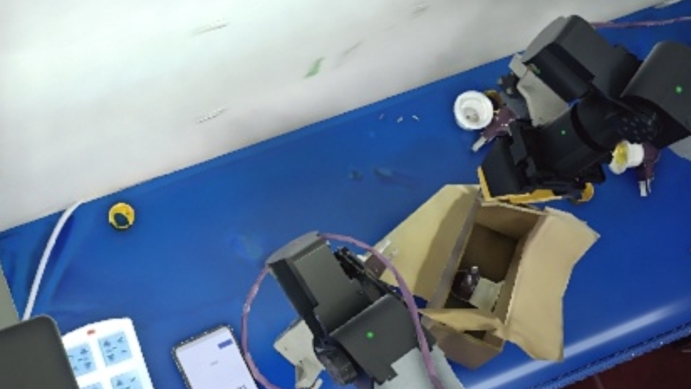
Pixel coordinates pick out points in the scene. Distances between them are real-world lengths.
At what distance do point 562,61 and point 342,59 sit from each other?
29.6 cm

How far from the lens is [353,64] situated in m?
1.46

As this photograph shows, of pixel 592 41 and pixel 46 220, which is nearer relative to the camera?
pixel 592 41

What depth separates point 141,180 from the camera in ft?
5.07

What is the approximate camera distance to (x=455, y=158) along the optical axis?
162.9 cm

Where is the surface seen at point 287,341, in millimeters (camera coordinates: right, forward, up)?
(-58, 1323, -148)

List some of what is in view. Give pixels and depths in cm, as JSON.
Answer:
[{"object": "plug-in electrical fixture", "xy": [482, 294], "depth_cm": 154.0}]

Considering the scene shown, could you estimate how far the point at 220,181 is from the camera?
1566 millimetres

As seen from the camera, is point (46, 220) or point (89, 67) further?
point (46, 220)

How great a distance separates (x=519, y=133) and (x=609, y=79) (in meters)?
0.12

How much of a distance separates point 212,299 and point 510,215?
14.24 inches

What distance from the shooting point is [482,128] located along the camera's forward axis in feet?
5.41

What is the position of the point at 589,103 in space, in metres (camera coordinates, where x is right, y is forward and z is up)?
(0.227, 1.248, 0.085)

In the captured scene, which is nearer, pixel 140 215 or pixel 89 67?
pixel 89 67

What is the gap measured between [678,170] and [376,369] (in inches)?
27.96

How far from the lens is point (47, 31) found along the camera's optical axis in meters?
1.05

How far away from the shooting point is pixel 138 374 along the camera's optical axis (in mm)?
1447

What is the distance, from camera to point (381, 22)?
1370 mm
